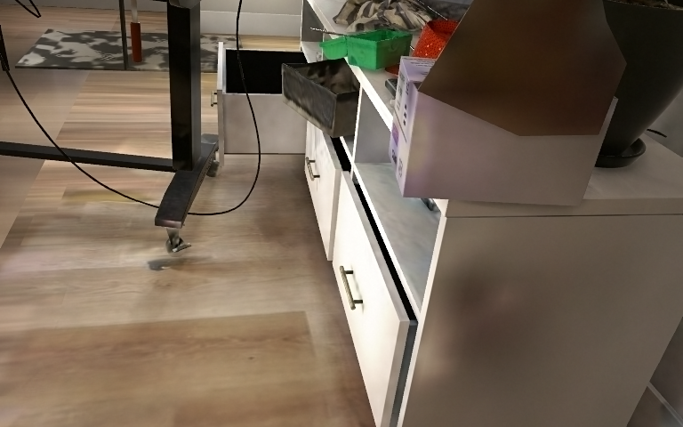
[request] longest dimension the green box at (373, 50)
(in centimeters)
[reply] 18.2 cm
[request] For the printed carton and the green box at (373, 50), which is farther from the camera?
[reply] the green box
